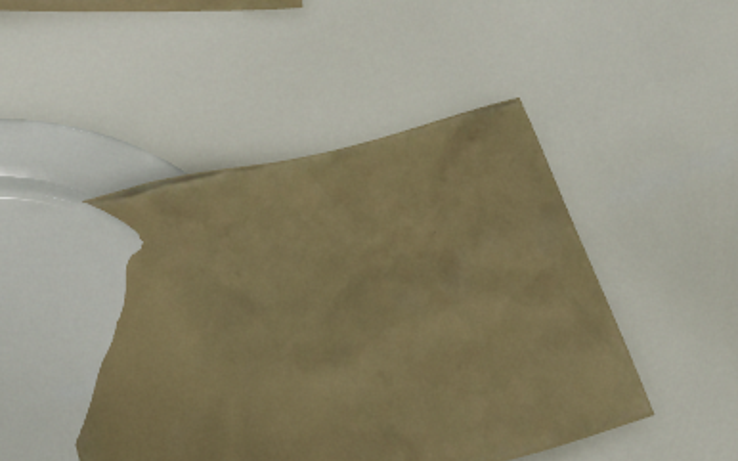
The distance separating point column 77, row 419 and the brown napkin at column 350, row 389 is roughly 7.7 centimetres.
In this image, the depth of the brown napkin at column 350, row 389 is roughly 46.6 centimetres.
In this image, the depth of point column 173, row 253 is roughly 46.7 centimetres.
